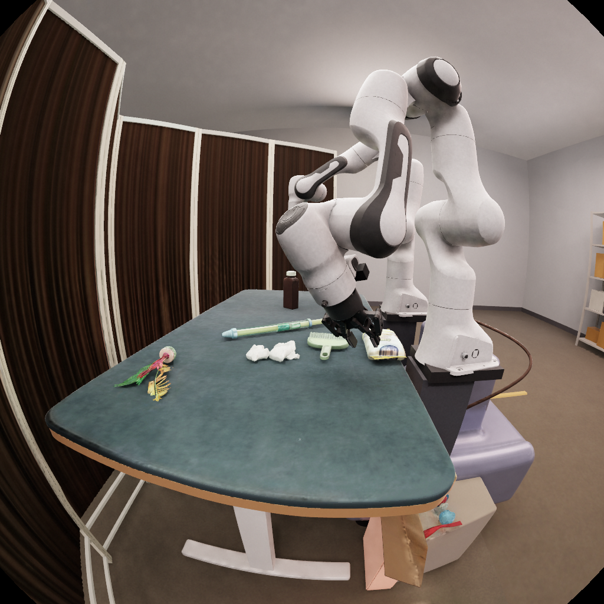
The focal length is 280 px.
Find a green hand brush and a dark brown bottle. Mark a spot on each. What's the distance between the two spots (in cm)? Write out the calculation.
Green hand brush: at (341, 344), depth ≈ 74.3 cm
Dark brown bottle: at (288, 296), depth ≈ 117.8 cm
Difference across the image ≈ 21.4 cm
Depth difference = 117.8 - 74.3 = 43.5 cm
Total distance = √(difference across the image² + depth difference²) = √(21.4² + 43.5²) = 48.5 cm
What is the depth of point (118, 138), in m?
1.05
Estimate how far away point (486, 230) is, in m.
0.44
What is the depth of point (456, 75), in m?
0.37
